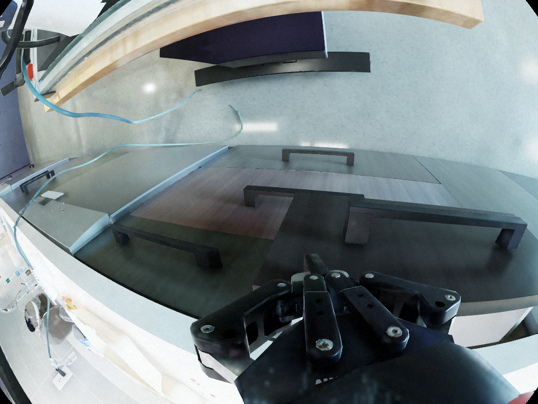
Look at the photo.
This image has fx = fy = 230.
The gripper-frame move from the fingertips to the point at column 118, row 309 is 21 centimetres left, 8 centimetres down and 3 centimetres forward.
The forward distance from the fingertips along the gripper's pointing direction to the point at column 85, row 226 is 18 centimetres.
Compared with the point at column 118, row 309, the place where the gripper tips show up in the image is higher.
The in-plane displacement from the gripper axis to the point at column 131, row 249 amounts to 26 centimetres left and 5 centimetres down.
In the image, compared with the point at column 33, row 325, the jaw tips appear higher.
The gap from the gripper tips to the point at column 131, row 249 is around 31 centimetres.
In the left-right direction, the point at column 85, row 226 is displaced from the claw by 40 centimetres left.
